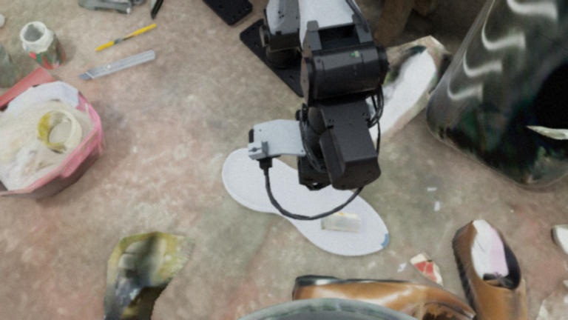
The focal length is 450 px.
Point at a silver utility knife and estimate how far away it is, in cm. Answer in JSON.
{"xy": [143, 56], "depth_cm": 94.2}
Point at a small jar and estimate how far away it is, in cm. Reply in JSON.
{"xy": [33, 43], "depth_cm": 86.0}
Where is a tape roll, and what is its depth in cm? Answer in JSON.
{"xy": [68, 142], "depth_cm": 76.4}
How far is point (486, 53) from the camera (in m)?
0.62
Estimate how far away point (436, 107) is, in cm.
79.6
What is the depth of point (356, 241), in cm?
80.2
